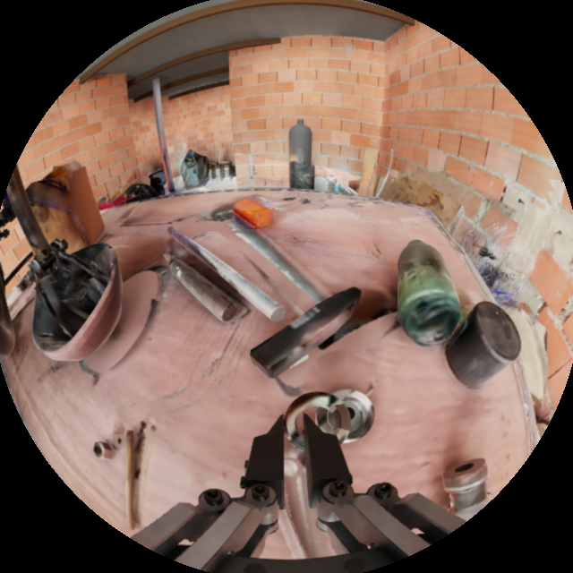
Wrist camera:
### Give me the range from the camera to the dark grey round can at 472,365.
Approximately 11 centimetres.

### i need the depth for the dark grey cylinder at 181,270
Approximately 21 centimetres.

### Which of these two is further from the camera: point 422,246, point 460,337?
Point 422,246.

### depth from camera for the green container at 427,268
Approximately 15 centimetres.

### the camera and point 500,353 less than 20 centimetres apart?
Yes.

